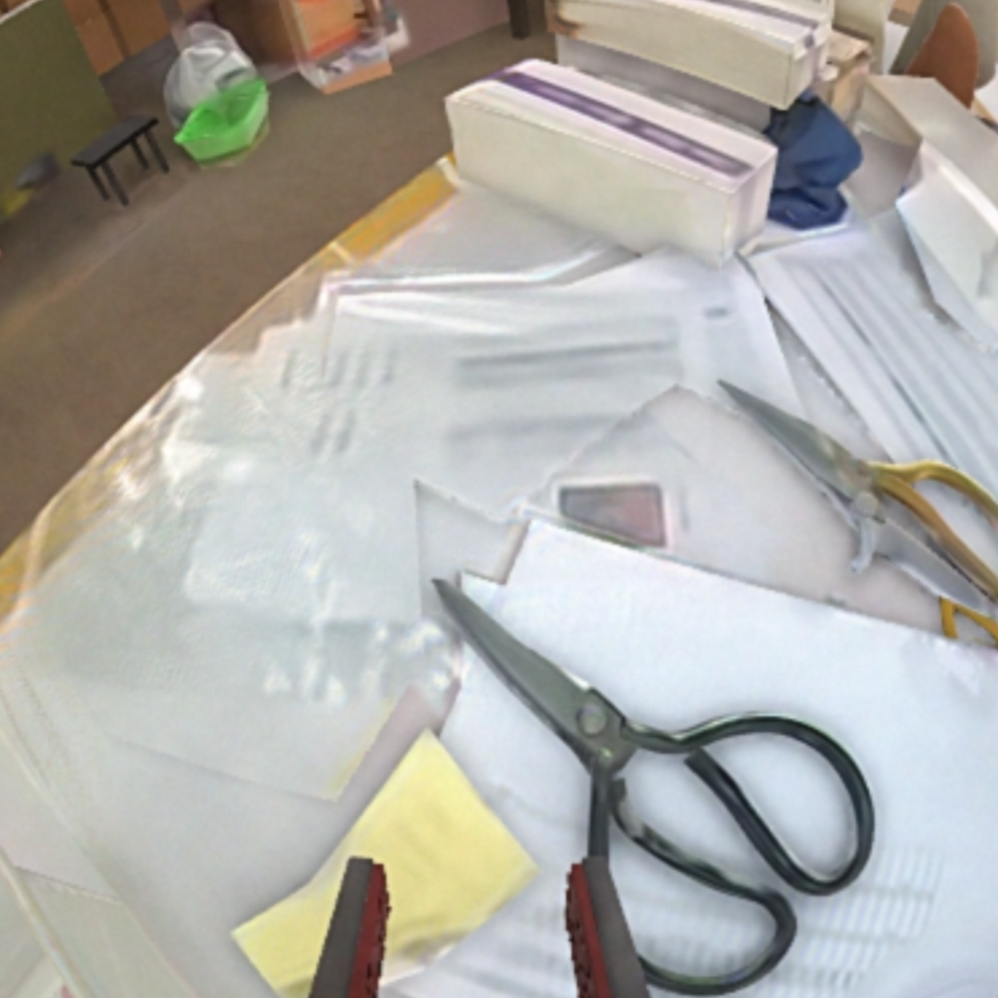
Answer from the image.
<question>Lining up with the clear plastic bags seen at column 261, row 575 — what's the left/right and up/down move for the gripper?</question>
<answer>Left by 0.111 m; up by 0.005 m.</answer>
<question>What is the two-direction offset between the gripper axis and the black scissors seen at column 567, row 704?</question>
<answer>Right by 0.040 m; down by 0.029 m.</answer>
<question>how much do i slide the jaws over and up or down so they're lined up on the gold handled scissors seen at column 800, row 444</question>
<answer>Right by 0.176 m; up by 0.075 m.</answer>
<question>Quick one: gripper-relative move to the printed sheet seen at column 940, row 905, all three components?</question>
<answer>Right by 0.204 m; down by 0.111 m; forward by 0.046 m.</answer>
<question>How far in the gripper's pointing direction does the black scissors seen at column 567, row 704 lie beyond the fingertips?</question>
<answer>About 0.138 m.</answer>
